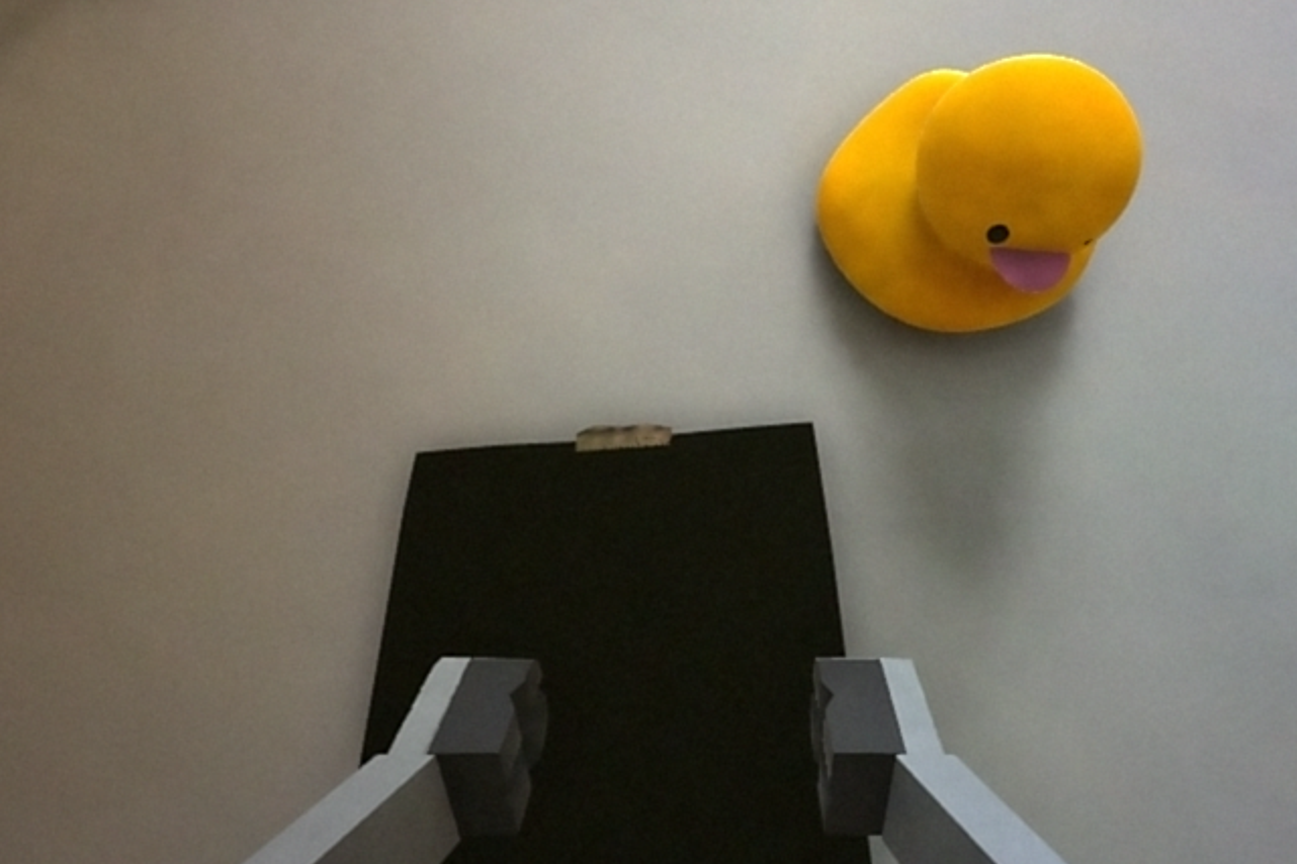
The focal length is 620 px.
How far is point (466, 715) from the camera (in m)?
0.085
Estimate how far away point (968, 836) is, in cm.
7.1
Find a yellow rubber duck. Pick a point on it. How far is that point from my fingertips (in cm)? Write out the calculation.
Where the fingertips would meet: pixel (678, 680), depth ≈ 10.1 cm
Yellow rubber duck: pixel (939, 183), depth ≈ 12.2 cm
Forward = object depth - fingertip depth = 12.2 - 10.1 = 2.1 cm
Right of the fingertips ≈ 5.0 cm
Down from the fingertips ≈ -8.8 cm
Distance = √(forward² + right² + down²) = √(2.1² + 5.0² + (-8.8)²) = 10.3 cm
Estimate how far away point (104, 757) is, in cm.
13.1
